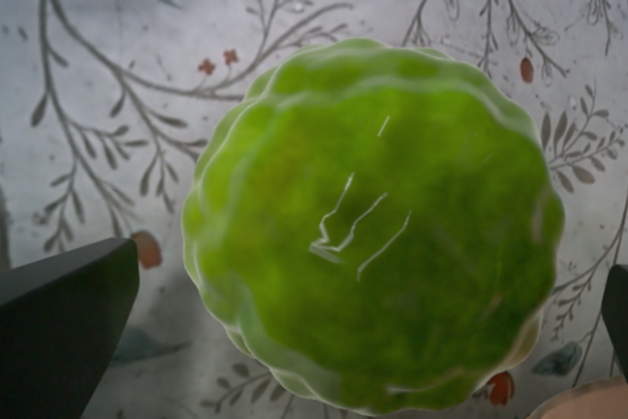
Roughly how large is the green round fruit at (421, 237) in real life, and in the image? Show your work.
Physical size ≈ 6.7 cm
Opposite edges: (193, 170), (557, 278)
Apparent size = √((557 - 193)² + (278 - 170)²) = 380 px
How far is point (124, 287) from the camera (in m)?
0.103
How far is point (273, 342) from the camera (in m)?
0.099
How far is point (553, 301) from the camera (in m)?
0.207
